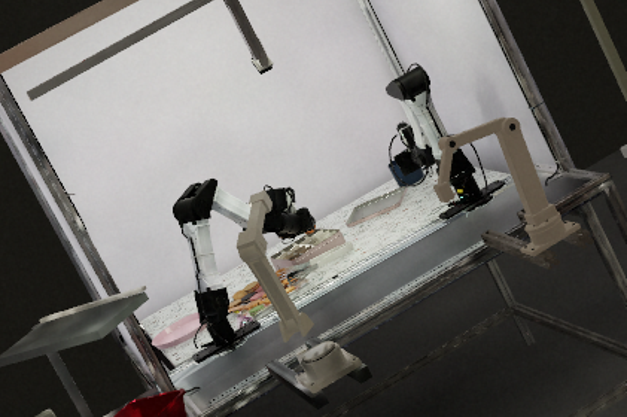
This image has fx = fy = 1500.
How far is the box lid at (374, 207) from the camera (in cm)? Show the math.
Actual span ≈ 19.5 cm
Edges: (347, 219), (404, 195)
Apparent span = √((404 − 347)² + (219 − 195)²) = 62 px
Depth = focal length × actual span / apparent span = 1500 × 19.5 / 62 = 471.8 cm
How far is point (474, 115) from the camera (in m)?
4.523
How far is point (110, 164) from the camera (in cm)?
475.4
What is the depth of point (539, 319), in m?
4.863
